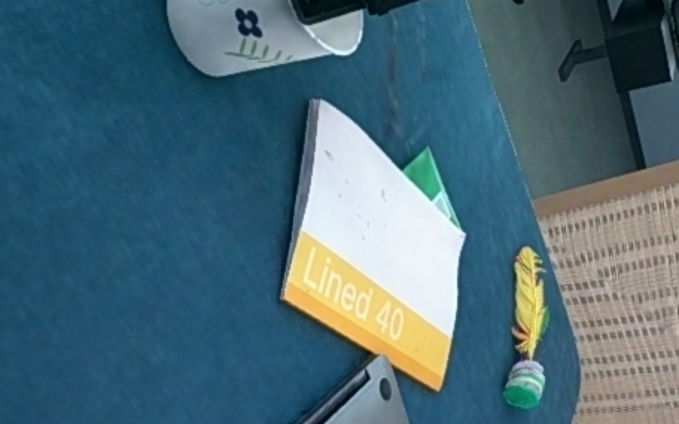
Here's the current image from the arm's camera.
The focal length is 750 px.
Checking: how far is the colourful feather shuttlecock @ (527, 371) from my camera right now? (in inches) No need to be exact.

~29 inches.

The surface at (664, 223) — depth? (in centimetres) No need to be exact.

~104 centimetres.

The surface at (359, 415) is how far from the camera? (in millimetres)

~487 millimetres.

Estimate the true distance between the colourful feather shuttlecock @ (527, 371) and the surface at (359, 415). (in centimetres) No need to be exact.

~30 centimetres.

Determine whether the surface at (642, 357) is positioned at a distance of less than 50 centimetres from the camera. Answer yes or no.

No.

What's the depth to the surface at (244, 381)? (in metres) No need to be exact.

~0.43 metres.

